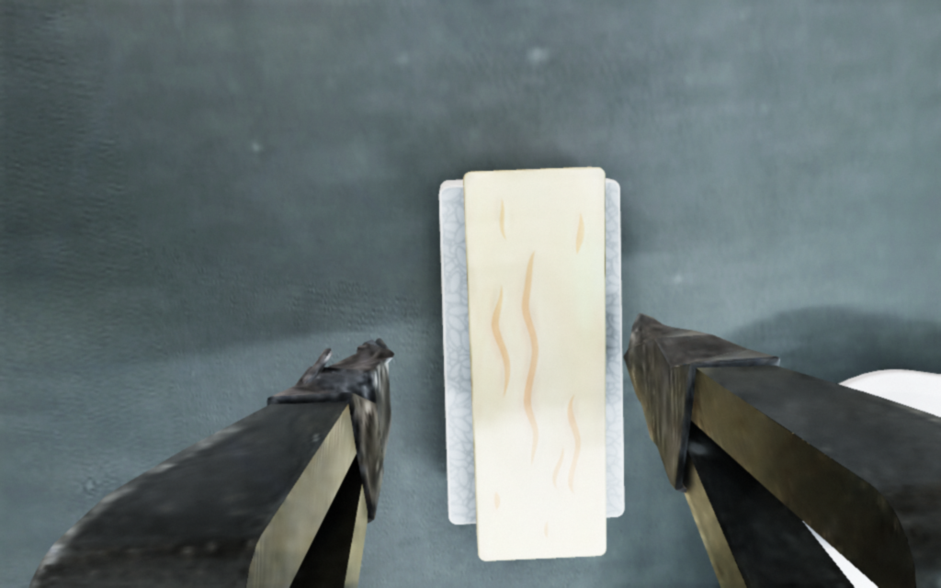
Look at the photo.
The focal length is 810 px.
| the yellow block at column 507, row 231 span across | 0.025 m |
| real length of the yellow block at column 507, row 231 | 0.075 m |
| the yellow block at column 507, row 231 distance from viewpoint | 0.147 m |
